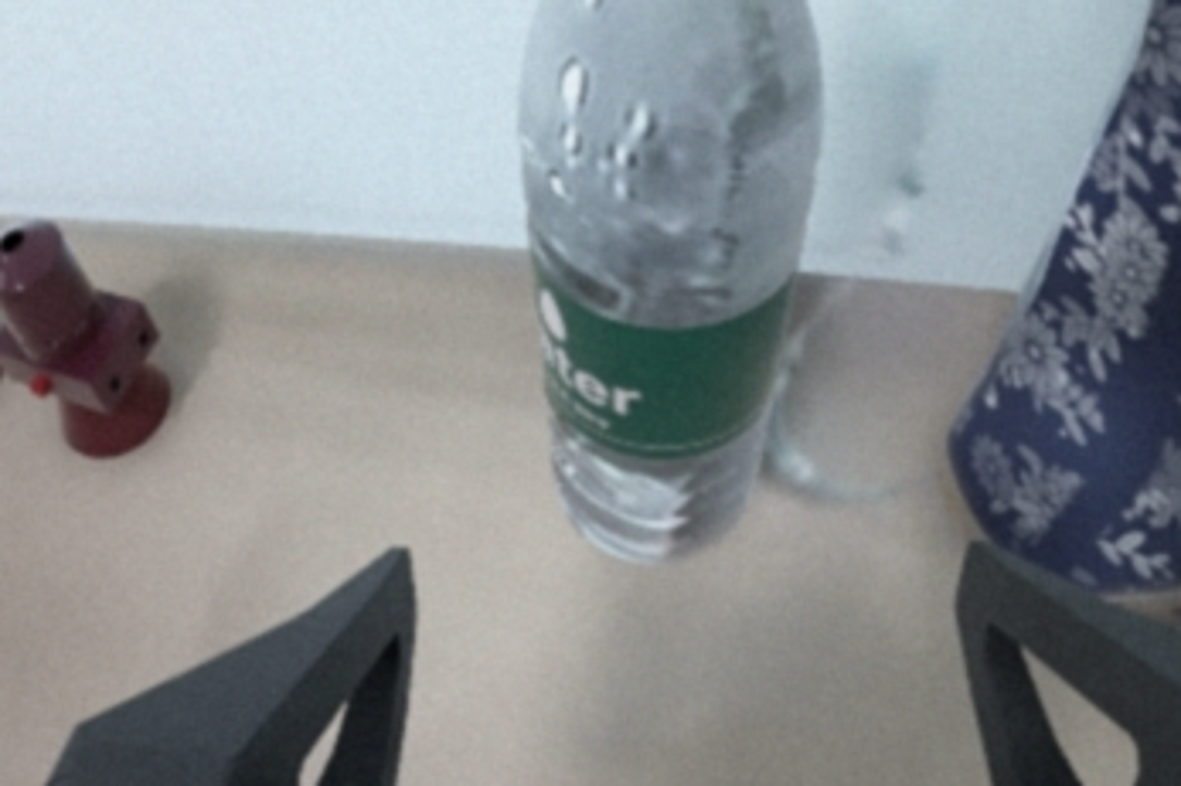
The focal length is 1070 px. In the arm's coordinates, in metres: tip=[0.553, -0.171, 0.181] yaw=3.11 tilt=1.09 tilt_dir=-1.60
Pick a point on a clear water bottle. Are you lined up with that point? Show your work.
Clear water bottle: pixel (658, 345)
Going straight down, the gripper lands at: (663, 777)
Error right in the image ≈ -0.003 m
Error up in the image ≈ 0.061 m
Image right, in the arm's axes = (cos(yaw), sin(yaw)) = (cos(3.11), sin(3.11)) = (-1.000, 0.032)
Image up, in the arm's axes = (-sin(yaw), cos(yaw)) = (-0.032, -1.000)
Move = error right × image right + error up × image up = -0.003 × (-1.000, 0.032) + 0.061 × (-0.032, -1.000) = (0.001, -0.061) m
Target = tip + move = (0.553, -0.171) + (0.001, -0.061) = (0.554, -0.232) m
Distance to move = √(0.001² + (-0.061)²) = 0.061 m
Lined up (within 0.02 m)? 0.061 ≥ 0.02, so no
